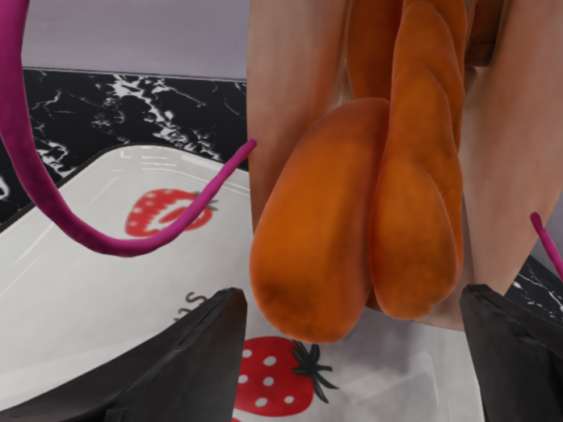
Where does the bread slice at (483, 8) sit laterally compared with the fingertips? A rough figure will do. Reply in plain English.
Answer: Something like 10cm to the right.
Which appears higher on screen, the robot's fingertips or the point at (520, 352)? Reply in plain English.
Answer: In the camera image, the robot's fingertips appear higher than the point at (520, 352).
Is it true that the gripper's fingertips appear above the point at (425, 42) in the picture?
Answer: No.
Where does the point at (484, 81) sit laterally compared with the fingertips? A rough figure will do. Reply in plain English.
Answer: Something like 11cm to the right.
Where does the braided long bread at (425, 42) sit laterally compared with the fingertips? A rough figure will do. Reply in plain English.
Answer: Something like 4cm to the right.
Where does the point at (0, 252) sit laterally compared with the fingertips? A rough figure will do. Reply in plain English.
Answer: Something like 17cm to the left.
